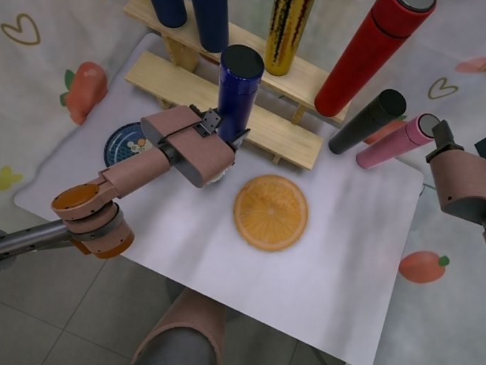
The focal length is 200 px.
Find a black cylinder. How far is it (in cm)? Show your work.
Position in the image: (391, 102)
Edges: (379, 94), (395, 119)
Apparent size = √((395 - 379)² + (119 - 94)²) = 30 px
True size ≈ 6.2 cm
Depth = focal length · true size / apparent size = 200 · 6.2 / 30 = 41.3 cm
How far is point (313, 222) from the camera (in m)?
0.572
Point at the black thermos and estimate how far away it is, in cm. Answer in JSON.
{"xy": [340, 144], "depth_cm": 56.7}
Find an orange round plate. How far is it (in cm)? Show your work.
Position in the image: (271, 227)
Edges: (270, 174), (270, 250)
Apparent size = 250 - 174 = 76 px
True size ≈ 20.8 cm
Depth = focal length · true size / apparent size = 200 · 20.8 / 76 = 54.7 cm
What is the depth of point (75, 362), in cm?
102.0
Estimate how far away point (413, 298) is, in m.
0.542
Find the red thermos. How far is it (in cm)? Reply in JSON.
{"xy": [354, 67], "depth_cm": 31.2}
